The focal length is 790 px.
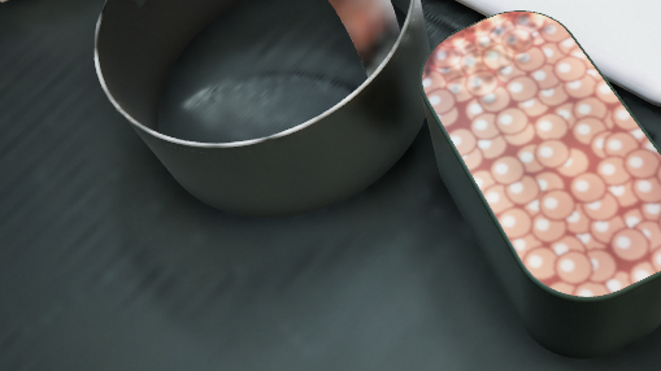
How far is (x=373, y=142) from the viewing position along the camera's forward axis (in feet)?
0.566

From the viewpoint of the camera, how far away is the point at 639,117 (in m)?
0.176

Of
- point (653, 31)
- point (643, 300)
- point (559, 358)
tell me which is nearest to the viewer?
point (643, 300)

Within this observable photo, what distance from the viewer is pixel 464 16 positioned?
0.664 feet

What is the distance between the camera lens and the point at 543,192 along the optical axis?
0.137 m

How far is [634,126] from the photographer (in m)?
0.139

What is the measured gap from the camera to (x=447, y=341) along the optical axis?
0.162 metres

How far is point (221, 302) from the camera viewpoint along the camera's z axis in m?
0.179

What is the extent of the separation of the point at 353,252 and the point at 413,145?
3.0 cm

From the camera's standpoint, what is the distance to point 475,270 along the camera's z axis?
0.168m

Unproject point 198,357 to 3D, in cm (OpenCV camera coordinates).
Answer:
(-2.9, 3.8, 17.4)

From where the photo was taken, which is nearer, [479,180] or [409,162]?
[479,180]

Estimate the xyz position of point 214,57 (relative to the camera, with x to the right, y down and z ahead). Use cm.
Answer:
(-3.1, -3.5, 21.6)

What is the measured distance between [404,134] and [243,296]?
52 mm

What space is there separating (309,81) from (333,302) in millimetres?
62
